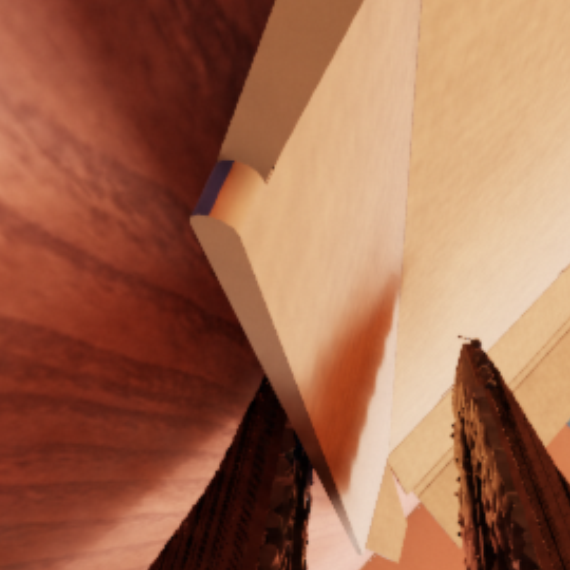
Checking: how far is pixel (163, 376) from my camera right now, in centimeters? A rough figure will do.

It's about 9 cm away.

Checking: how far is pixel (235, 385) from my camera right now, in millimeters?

Close to 116 mm.

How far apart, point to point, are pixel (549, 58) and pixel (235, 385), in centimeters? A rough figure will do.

My estimate is 8 cm.

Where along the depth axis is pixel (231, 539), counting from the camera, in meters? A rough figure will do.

Its depth is about 0.08 m.

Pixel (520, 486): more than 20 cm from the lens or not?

Nope

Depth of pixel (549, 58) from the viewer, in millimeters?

About 102 mm from the camera.

